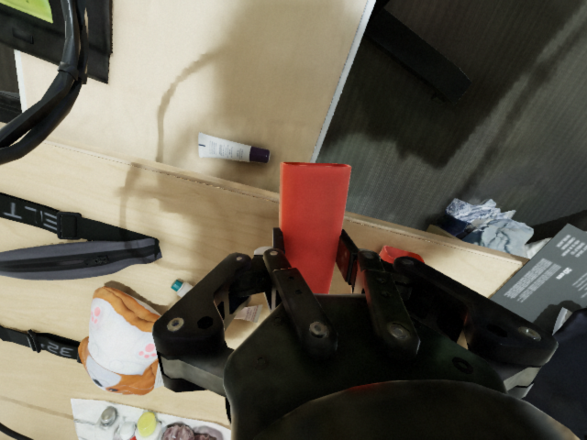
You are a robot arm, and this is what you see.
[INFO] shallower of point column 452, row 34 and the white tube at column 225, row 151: white tube at column 225, row 151
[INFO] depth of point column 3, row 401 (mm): 292
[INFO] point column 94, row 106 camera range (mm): 223
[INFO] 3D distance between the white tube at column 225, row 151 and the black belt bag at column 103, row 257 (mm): 166
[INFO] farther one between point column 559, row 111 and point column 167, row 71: point column 559, row 111
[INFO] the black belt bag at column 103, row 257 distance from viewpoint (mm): 198
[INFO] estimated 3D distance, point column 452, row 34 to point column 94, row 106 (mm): 1109
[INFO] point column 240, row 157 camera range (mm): 243
